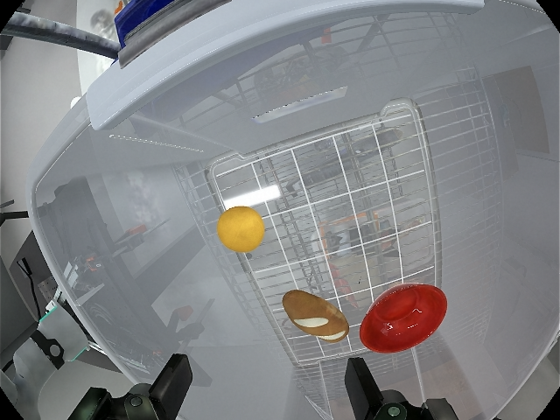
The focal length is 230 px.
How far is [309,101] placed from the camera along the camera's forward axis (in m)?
0.142

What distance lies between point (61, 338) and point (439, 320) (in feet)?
2.790

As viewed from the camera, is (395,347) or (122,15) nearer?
(122,15)

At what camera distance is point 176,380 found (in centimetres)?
8.1

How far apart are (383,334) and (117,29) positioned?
0.620 m

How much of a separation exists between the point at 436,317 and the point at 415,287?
114 mm

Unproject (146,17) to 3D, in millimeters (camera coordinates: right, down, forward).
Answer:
(-161, -232, 170)

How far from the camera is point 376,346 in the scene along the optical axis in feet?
1.085

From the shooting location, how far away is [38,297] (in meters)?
0.538

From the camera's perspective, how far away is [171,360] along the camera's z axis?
0.297 ft

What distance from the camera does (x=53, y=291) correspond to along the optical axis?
0.456 metres

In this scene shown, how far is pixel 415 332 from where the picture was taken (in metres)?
0.331

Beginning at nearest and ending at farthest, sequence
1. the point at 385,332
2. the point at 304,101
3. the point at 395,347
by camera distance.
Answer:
the point at 304,101
the point at 395,347
the point at 385,332

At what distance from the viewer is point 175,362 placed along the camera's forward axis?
89mm

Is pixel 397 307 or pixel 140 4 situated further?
pixel 397 307

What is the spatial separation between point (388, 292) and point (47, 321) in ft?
2.591

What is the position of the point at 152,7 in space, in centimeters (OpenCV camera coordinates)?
(-14.9, -23.8, 16.2)

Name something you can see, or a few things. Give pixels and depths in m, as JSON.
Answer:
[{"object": "red bowl", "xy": [410, 315], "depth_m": 0.352}, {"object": "yellow ball", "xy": [239, 220], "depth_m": 0.278}]
